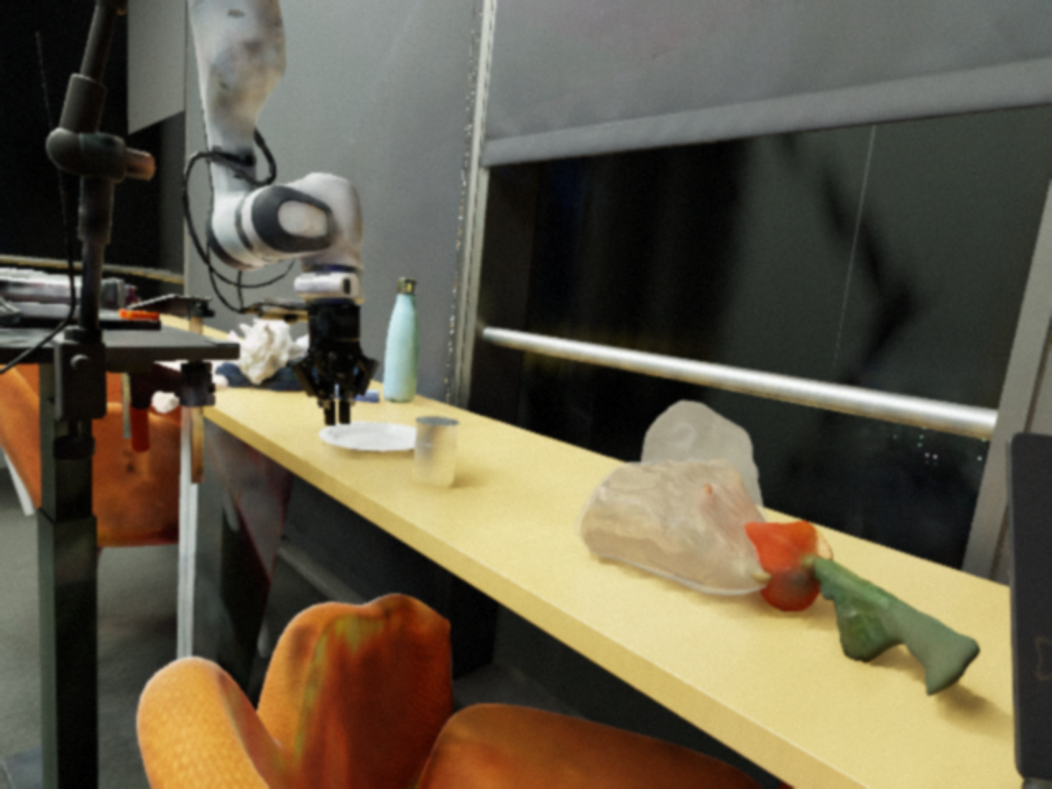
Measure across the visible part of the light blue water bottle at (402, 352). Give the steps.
Physical size: about 23.0 cm
Endpoints: (398, 402), (407, 294)
Apparent size = sqrt((407 - 398)^2 + (402 - 294)^2) = 108 px
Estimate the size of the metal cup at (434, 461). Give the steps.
Physical size: about 9.9 cm
Endpoints: (433, 488), (438, 415)
Apparent size = sqrt((438 - 433)^2 + (488 - 415)^2) = 73 px
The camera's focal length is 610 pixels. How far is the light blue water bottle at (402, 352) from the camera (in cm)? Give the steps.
Depth = focal length * physical size / apparent size = 610 * 23.0 / 108 = 129.9 cm
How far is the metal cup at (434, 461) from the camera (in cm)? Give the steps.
Depth = focal length * physical size / apparent size = 610 * 9.9 / 73 = 82.7 cm
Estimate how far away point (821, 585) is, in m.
0.53
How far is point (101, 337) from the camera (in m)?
0.58
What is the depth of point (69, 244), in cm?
54.9
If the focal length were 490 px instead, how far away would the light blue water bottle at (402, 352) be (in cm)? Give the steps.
Depth = focal length * physical size / apparent size = 490 * 23.0 / 108 = 104.4 cm
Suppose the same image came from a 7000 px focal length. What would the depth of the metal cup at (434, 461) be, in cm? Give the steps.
Depth = focal length * physical size / apparent size = 7000 * 9.9 / 73 = 949.3 cm
